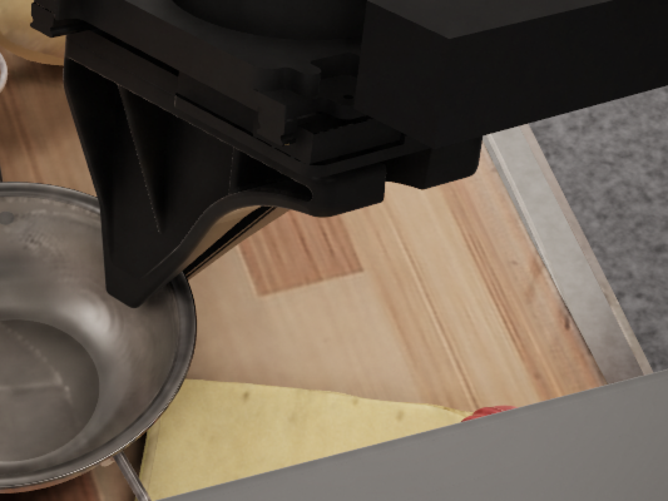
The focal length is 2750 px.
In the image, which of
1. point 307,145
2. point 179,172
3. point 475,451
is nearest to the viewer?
point 475,451

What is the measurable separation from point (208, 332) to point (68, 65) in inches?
3.72

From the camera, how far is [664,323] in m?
1.523

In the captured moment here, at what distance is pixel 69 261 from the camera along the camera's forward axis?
0.752 metres

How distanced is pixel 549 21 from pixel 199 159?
5.28 inches

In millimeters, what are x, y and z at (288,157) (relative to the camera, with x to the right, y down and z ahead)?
(-10, -22, 634)

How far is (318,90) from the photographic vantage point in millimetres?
634

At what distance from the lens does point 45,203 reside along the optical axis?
0.744 metres

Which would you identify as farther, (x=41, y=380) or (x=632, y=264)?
(x=632, y=264)

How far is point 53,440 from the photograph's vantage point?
0.727 m

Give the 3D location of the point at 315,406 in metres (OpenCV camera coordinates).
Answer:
(-0.005, 0.041, 0.729)

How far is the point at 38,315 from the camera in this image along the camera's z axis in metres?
0.752

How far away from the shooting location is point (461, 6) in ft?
1.932

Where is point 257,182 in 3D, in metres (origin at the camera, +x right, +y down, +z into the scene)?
(-0.019, -0.017, 0.674)

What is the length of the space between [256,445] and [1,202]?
0.097m

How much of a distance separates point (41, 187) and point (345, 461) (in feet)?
1.042

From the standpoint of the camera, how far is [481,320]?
75.9cm

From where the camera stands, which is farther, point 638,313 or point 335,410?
point 638,313

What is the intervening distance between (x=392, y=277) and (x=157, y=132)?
10.0 centimetres

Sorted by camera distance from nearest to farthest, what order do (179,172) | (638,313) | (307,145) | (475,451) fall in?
(475,451) → (307,145) → (179,172) → (638,313)

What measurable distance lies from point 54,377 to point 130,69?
0.103 meters

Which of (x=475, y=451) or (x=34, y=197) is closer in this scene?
(x=475, y=451)

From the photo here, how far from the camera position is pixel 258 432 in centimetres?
72.5
